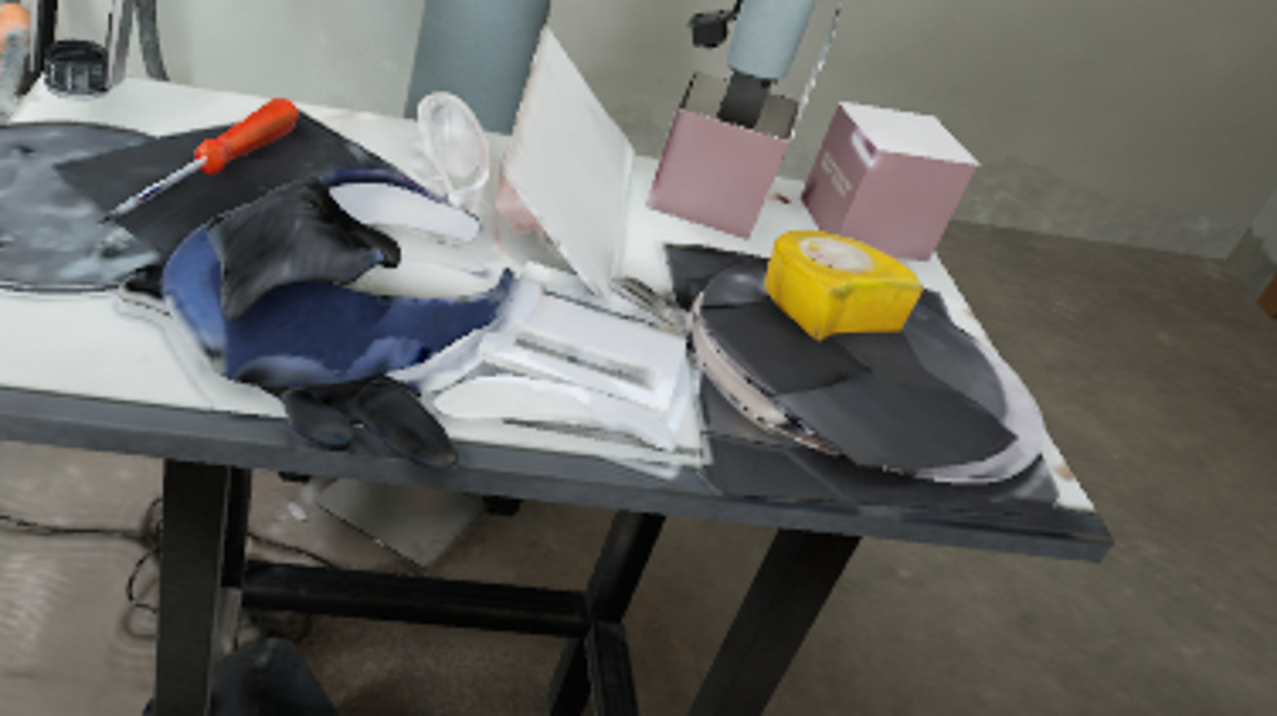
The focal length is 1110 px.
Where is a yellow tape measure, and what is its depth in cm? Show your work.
Position in the image: (884, 300)
Edges: (767, 271), (912, 308)
Apparent size = √((912 - 767)² + (308 - 271)²) = 150 px
True size ≈ 10.1 cm
Depth = focal length · true size / apparent size = 1110 · 10.1 / 150 = 74.7 cm
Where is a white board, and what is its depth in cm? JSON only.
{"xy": [548, 181], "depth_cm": 75.9}
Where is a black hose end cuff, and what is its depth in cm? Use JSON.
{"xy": [86, 72], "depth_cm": 77.6}
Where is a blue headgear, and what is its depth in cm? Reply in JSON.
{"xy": [405, 330], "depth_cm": 65.6}
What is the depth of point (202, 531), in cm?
73.0
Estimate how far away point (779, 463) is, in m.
0.67
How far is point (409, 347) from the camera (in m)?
0.65
